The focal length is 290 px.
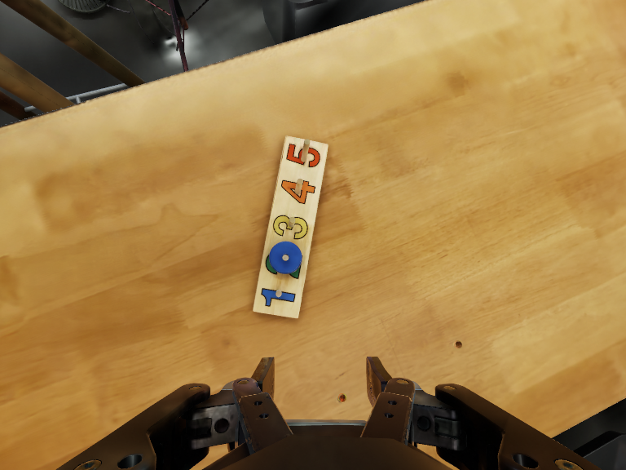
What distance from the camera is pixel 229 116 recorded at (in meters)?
0.37

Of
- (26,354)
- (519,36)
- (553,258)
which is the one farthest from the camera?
(519,36)

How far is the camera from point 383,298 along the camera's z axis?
14.27 inches

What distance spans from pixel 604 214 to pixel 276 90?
18.81 inches

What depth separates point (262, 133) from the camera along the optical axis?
0.37 m

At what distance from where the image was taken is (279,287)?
34.0cm

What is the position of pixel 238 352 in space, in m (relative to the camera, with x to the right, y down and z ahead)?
(-0.087, 0.137, 0.340)

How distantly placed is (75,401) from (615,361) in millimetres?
662

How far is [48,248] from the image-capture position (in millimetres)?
332

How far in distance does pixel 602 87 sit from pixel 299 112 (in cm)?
44.5

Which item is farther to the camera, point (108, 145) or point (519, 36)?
point (519, 36)

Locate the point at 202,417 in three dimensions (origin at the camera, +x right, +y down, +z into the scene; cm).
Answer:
(-4.4, 7.2, 11.5)

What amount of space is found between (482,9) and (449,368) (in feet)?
1.63

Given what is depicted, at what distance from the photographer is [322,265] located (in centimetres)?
35.9

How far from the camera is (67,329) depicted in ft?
1.07

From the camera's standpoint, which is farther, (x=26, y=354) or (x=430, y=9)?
(x=430, y=9)

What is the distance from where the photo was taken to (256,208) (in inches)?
14.13

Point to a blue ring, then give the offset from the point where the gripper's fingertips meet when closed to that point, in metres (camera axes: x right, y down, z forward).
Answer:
[273,259], offset (-0.050, -0.053, 0.159)

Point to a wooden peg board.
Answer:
(290, 184)
